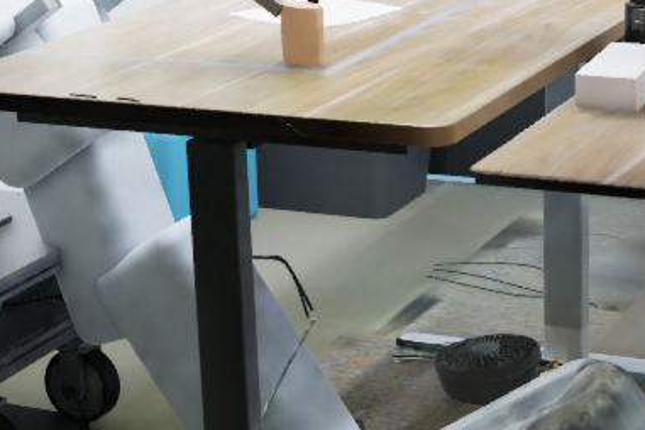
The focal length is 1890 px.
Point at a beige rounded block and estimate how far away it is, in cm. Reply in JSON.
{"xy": [307, 44], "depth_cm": 247.6}
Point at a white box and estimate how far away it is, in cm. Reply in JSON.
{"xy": [628, 80], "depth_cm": 233.0}
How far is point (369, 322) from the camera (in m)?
4.057
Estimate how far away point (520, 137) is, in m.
2.249
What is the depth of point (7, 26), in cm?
310.8
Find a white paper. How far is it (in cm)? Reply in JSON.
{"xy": [337, 16], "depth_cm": 281.1}
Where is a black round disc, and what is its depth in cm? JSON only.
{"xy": [469, 381], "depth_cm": 356.0}
